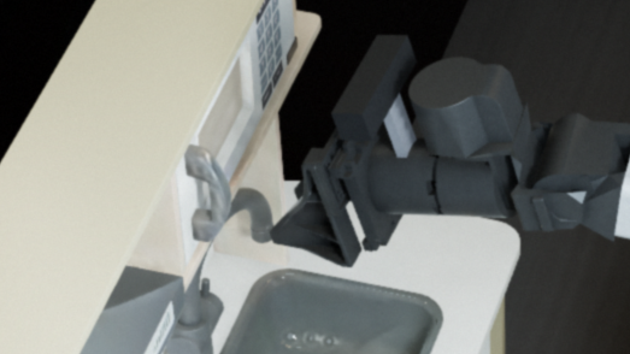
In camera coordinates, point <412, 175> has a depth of 2.13 m.
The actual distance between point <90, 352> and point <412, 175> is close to 0.28 m.
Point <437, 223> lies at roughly 2.70 m from the camera.
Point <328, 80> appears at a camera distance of 3.68 m.
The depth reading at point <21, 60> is 3.74 m.
